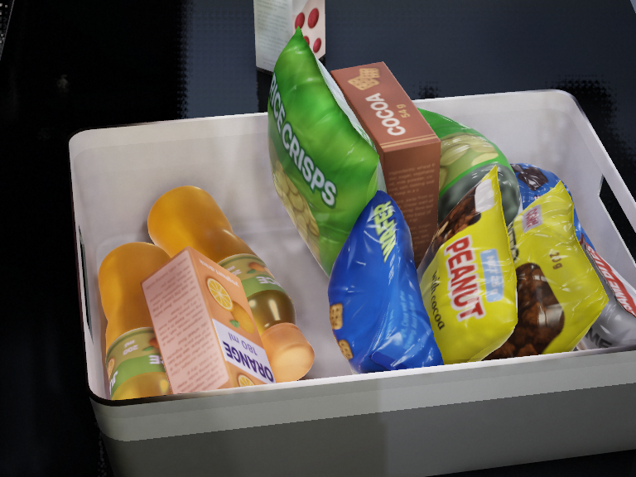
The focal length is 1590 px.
Prompt: What's the depth to the orange drink carton near <190, 293>? Give it in inches. Format: JSON
Response: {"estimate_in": 34.5}

Prompt: Is the blue wafer packet near <363, 310> further away from the camera than point <635, 19>? Format: JSON
Response: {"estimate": false}

Prompt: Can you tell how far the yellow snack bag near <472, 324> is from the camera? Give it in inches. Format: JSON
Response: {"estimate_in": 32.5}

Prompt: In three-dimensional space, how far apart are the orange drink carton near <190, 293> and the blue wafer packet near <363, 310>? Give it in inches. Format: JSON
Response: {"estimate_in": 3.8}

Prompt: the depth at point <80, 320>? Give it in inches. Format: JSON
Response: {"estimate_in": 33.1}

Prompt: How far is point <401, 234> from me, looking through this camera? Give it in inches. Format: JSON
Response: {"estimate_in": 34.7}

Prompt: Range to the green snack bag near <307, 182>? Give it in inches. Format: JSON
Response: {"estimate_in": 36.0}

Prompt: how far away is point <486, 136> from the camera in this shot
Give it in inches. Format: JSON
Response: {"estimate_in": 41.1}

